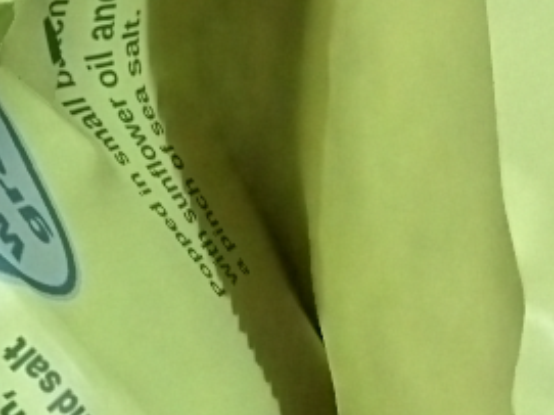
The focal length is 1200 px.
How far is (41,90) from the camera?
23.6cm

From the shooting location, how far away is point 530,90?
145mm

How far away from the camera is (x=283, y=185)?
0.268 metres

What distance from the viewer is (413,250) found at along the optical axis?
0.195 metres

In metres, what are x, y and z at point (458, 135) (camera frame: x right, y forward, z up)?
(0.028, 0.186, 0.011)

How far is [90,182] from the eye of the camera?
0.735ft

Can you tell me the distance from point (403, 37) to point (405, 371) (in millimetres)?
55

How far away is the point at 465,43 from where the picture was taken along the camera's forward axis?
18.4 cm

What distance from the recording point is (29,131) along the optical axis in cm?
21.6

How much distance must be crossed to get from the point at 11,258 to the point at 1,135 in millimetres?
24

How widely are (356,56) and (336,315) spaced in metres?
0.047

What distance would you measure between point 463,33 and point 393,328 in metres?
0.051

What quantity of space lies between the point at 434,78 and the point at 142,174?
0.075m

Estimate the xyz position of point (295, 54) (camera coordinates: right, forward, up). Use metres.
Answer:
(0.004, 0.261, 0.033)

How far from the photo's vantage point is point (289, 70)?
0.862 feet

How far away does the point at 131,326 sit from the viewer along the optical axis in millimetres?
210

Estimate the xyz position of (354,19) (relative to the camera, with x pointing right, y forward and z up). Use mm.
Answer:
(14, 211, 33)
